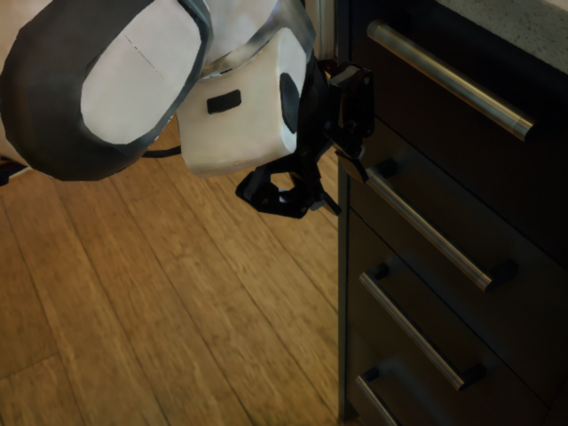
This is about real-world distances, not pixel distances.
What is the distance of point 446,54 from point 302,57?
173mm

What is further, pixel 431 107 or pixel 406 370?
pixel 406 370

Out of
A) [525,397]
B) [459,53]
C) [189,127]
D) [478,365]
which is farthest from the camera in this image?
[478,365]

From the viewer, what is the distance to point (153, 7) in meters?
0.259

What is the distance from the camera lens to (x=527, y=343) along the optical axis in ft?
1.758

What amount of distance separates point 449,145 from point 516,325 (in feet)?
0.554

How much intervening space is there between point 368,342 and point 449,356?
20.4cm

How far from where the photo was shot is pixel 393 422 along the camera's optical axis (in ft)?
2.677

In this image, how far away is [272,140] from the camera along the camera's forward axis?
324 mm

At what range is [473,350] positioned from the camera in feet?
2.036

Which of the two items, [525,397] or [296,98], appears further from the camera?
[525,397]

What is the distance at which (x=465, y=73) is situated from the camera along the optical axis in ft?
1.533

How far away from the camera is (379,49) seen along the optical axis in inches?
21.86

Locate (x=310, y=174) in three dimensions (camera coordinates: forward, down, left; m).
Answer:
(0.459, -0.029, -0.019)

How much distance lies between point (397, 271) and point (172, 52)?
1.582 feet

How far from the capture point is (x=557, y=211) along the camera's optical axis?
0.441 meters

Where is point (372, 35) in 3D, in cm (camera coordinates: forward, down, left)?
(49.2, -14.1, -7.0)

